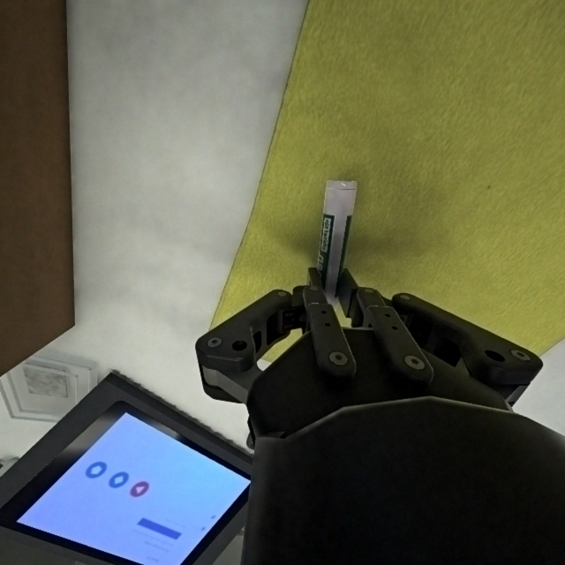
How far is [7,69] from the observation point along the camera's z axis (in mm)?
113

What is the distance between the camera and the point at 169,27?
0.421ft

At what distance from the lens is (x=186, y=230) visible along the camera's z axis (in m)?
0.182

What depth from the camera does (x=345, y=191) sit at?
126mm

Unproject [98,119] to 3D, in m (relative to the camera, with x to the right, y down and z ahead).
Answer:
(-0.128, -0.113, 0.150)

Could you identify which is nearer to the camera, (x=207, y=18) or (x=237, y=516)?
(x=207, y=18)

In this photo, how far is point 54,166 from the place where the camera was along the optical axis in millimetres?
153

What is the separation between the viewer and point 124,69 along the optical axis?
0.452 ft

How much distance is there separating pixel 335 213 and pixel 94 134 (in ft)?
0.590

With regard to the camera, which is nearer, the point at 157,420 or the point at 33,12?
the point at 33,12

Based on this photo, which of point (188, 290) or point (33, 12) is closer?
point (33, 12)

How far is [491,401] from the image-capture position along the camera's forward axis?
6.7 cm

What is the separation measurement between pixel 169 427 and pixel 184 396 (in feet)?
0.144

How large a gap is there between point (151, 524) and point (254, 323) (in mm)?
393

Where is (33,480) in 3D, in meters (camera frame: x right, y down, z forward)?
(-0.280, 0.223, 0.243)

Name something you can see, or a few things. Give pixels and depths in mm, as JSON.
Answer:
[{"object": "green white marker", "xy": [333, 247], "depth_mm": 141}]

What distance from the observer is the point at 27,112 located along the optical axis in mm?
128

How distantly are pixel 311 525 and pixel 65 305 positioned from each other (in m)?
0.282
